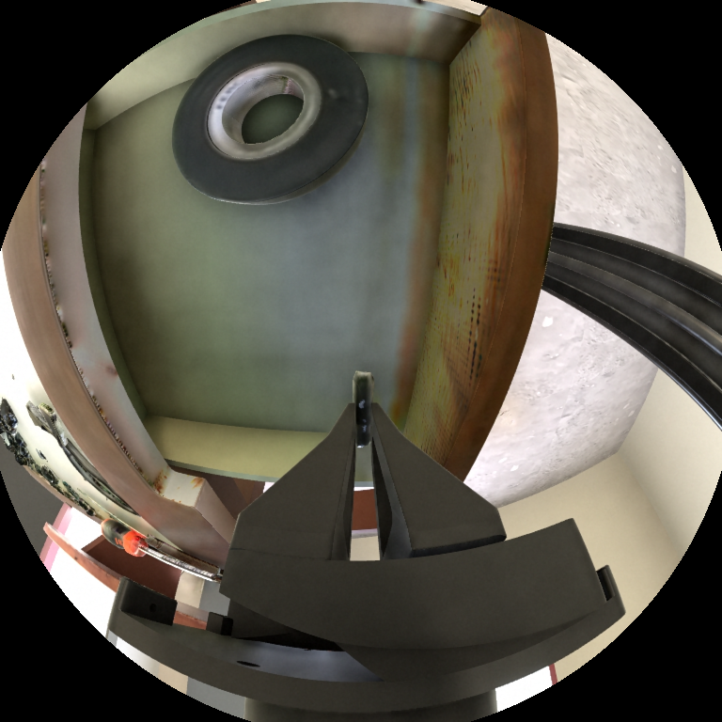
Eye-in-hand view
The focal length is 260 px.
**Is the black tape roll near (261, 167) to the gripper's left or to its right?**
Left.

**how far ahead of the gripper tips is the black tape roll along its axis**
6 mm.

**Along the gripper's own up/down axis, how far is the black tape roll from the gripper's pointing line?**
Up 101 mm.

